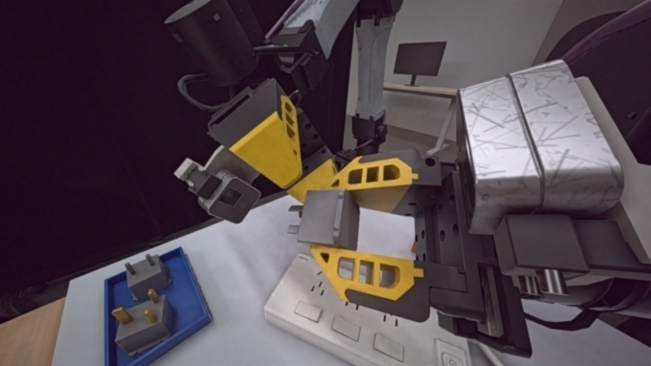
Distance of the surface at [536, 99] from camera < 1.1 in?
no
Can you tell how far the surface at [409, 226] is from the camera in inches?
15.3 in
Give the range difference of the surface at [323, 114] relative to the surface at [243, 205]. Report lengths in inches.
52.0 in
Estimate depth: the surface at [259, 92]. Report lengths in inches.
5.1 in
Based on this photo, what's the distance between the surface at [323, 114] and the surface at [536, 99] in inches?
61.5 in
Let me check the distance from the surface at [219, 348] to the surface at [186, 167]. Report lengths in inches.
7.6 in
